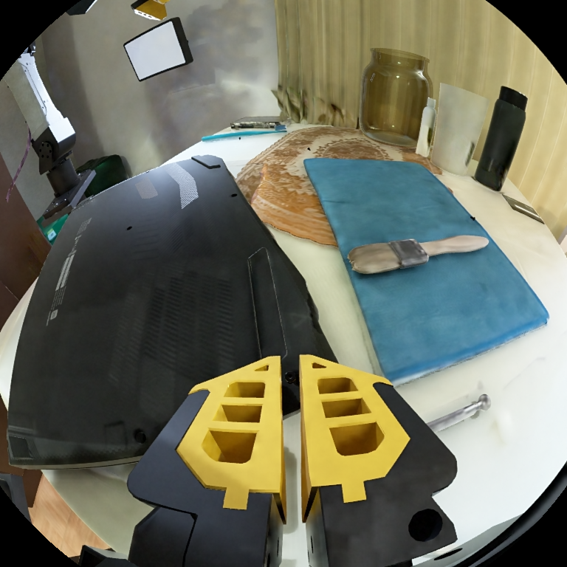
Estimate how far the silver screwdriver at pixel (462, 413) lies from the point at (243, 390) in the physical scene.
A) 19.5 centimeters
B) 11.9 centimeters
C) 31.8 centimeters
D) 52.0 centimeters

B)

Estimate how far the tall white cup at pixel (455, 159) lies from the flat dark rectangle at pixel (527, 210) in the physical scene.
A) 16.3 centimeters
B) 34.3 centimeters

A)

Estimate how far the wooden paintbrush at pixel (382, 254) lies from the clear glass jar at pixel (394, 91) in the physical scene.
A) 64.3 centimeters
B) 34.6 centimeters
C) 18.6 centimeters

B)

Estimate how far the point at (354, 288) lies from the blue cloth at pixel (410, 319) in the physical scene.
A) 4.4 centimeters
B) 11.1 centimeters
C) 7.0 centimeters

A)

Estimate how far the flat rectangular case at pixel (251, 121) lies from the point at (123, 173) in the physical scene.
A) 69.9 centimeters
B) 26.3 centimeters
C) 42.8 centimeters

A)

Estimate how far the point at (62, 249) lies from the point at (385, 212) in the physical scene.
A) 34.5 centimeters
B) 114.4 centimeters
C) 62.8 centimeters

A)

